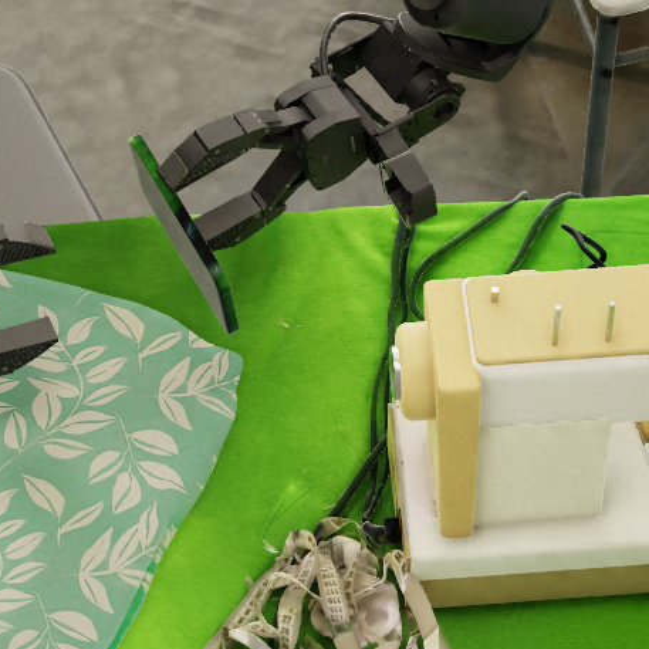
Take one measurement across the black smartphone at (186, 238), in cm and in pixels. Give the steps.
Real size ≈ 18.7 cm
Endpoints: (127, 139), (239, 326)
Apparent size = √((239 − 127)² + (326 − 139)²) = 218 px
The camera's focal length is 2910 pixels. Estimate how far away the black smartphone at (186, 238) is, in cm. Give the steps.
Distance from the camera = focal length × real size / apparent size = 2910 × 18.7 / 218 = 249.6 cm
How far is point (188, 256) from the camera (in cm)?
241.8
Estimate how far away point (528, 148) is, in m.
3.658
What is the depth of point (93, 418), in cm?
251.3
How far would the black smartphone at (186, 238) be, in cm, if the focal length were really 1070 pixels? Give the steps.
Distance from the camera = focal length × real size / apparent size = 1070 × 18.7 / 218 = 91.8 cm
